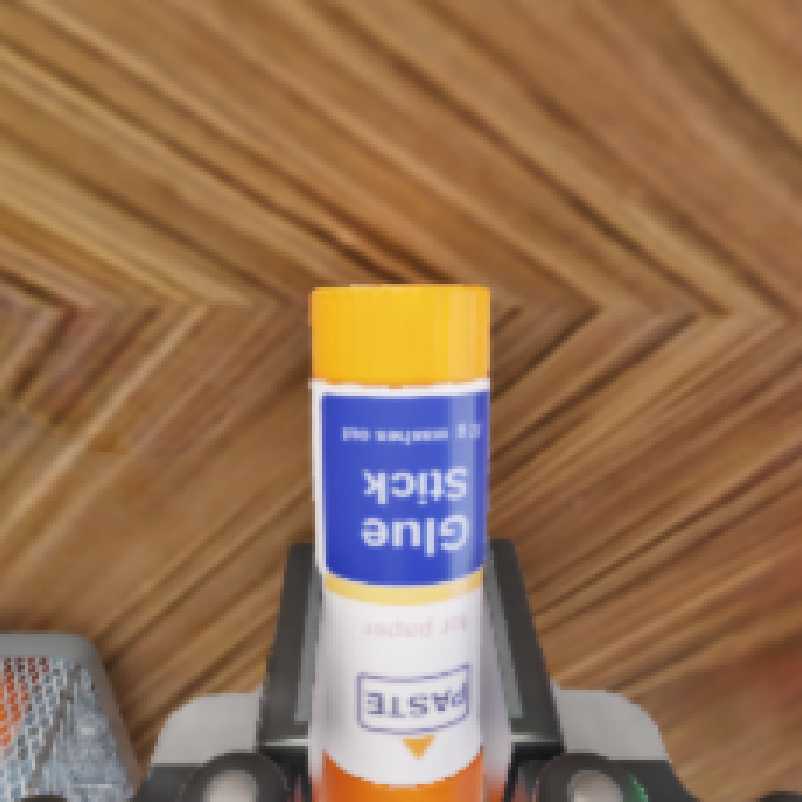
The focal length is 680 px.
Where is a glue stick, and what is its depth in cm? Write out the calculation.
Pixel: (372, 383)
Edges: (400, 288), (400, 784)
Apparent size = 784 - 288 = 496 px
Physical size ≈ 7.1 cm
Depth = focal length * physical size / apparent size = 680 * 7.1 / 496 = 9.7 cm
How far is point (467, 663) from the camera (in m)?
0.101
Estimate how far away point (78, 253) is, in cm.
11.3
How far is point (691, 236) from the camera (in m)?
0.112
